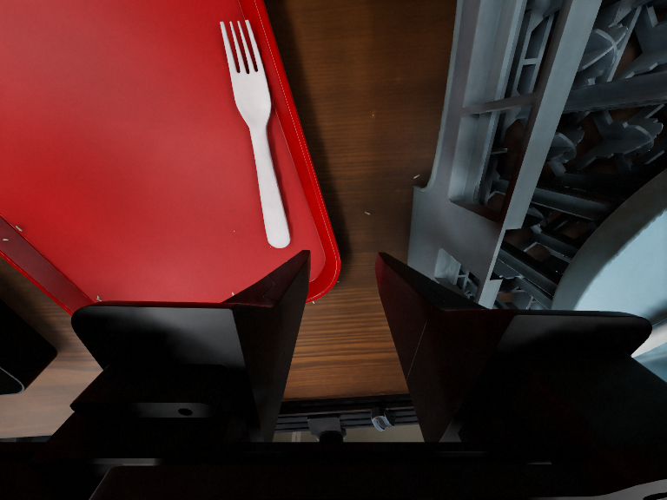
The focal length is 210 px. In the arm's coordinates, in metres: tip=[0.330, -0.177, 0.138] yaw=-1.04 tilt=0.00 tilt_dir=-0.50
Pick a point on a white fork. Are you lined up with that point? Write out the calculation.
White fork: pixel (247, 92)
Where the gripper would land: (336, 207)
Offset right in the picture: about -0.068 m
Offset up in the picture: about 0.083 m
Picture right, in the arm's axes = (cos(yaw), sin(yaw)) = (cos(-1.04), sin(-1.04)) = (0.506, -0.862)
Picture up, in the arm's axes = (-sin(yaw), cos(yaw)) = (0.862, 0.506)
Move = offset right * picture right + offset up * picture up = -0.068 * (0.506, -0.862) + 0.083 * (0.862, 0.506) = (0.037, 0.101) m
Goal = tip + move = (0.330, -0.177) + (0.037, 0.101) = (0.367, -0.076) m
Distance to move = sqrt(0.037^2 + 0.101^2) = 0.108 m
Lined up (within 0.02 m)? 0.108 >= 0.02, so no
